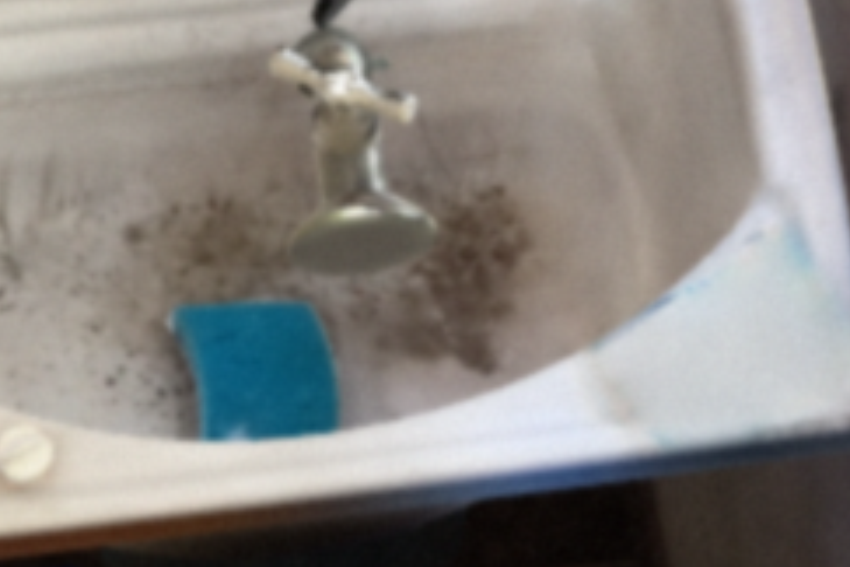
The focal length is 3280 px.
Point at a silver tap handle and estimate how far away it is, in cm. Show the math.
Position in the image: (334, 85)
Endpoints: (269, 64), (415, 108)
Span in the image = √((415 − 269)² + (108 − 64)²) = 152 px
True span ≈ 5.6 cm
Distance = focal length × true span ÷ span in the image = 3280 × 5.6 ÷ 152 = 120.8 cm
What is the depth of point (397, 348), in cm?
178.9
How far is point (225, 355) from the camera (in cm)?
174.9
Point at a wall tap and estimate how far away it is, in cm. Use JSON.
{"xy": [337, 239], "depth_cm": 121.5}
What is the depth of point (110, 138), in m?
1.72
